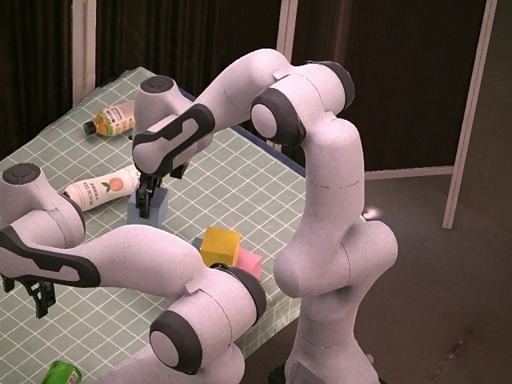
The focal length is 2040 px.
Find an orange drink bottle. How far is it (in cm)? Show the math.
Pixel: (118, 117)
Edges: (111, 106), (118, 133)
Size in the image = sqrt((118 - 111)^2 + (133 - 106)^2) = 28 px
Actual size: about 6.4 cm
Depth = focal length * actual size / size in the image = 2040 * 6.4 / 28 = 466.3 cm
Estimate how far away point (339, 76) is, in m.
3.821
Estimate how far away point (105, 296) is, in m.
4.284
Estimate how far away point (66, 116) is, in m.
4.689
